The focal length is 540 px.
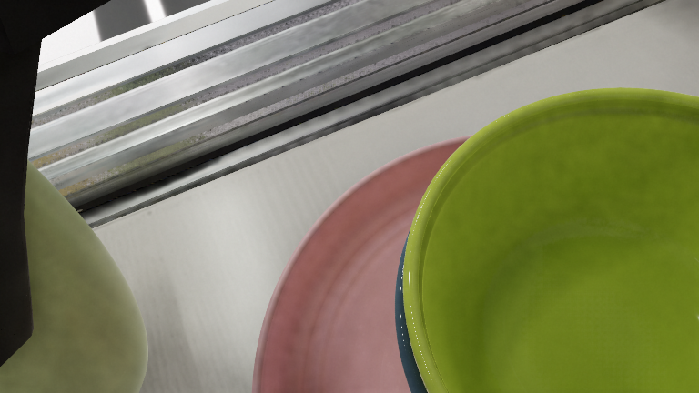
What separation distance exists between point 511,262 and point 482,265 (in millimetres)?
11

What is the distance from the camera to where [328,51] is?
31.5 centimetres

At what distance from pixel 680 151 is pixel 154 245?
0.753 ft

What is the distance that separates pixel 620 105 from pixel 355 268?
11.6cm

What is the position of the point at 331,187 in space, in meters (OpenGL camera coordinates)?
(-0.009, 0.004, -0.276)

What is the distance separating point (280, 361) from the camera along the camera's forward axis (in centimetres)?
19.2

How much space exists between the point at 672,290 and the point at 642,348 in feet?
0.069

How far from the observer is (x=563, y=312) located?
0.166 meters

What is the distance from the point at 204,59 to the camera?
323 millimetres

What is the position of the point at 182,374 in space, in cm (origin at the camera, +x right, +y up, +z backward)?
(-7.4, -7.9, -23.7)

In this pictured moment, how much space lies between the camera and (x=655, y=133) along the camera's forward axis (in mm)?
150

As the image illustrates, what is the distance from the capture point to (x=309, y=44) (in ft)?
1.010

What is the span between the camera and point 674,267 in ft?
0.540

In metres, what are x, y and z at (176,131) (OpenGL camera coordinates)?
(-0.094, 0.035, -0.290)

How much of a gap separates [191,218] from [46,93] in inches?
4.93

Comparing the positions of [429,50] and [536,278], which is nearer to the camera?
[536,278]

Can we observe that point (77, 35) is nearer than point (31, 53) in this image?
No

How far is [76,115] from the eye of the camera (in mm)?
302

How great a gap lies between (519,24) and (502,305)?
0.735 feet

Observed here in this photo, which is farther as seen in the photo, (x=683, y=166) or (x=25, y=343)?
(x=683, y=166)

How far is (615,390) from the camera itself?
0.503 ft

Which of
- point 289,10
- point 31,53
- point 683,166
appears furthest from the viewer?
point 289,10

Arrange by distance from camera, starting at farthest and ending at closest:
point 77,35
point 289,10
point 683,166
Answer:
point 77,35
point 289,10
point 683,166
